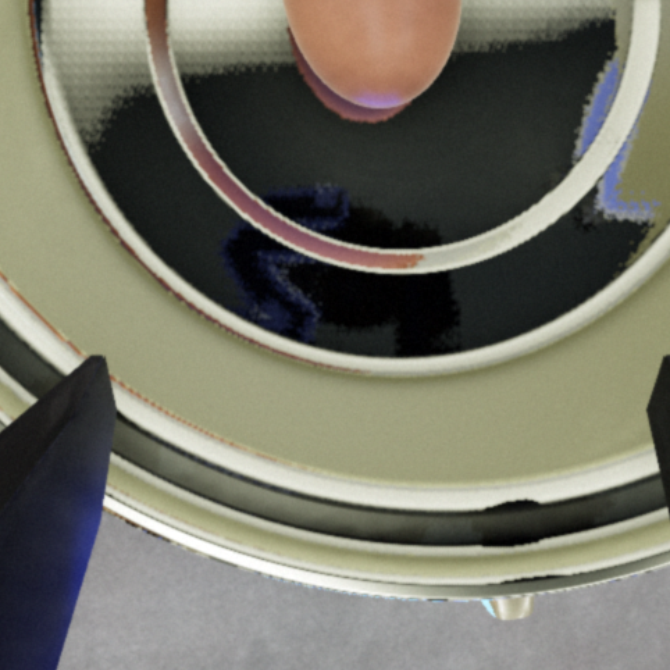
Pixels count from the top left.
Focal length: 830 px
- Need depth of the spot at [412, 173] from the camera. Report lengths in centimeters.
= 22.9
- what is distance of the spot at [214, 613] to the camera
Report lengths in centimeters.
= 28.9
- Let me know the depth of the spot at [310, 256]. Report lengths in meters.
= 0.228
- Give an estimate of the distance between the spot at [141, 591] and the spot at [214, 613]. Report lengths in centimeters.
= 2.7
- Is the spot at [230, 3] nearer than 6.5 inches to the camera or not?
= No
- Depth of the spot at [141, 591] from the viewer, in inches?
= 11.3
